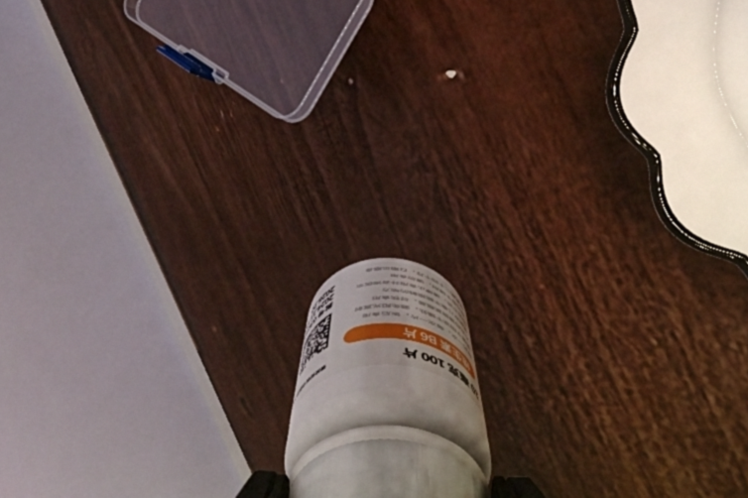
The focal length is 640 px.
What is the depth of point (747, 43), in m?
0.178
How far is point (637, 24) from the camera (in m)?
0.163
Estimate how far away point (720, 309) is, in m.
0.210
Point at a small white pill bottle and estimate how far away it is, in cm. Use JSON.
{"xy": [421, 387], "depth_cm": 9.4}
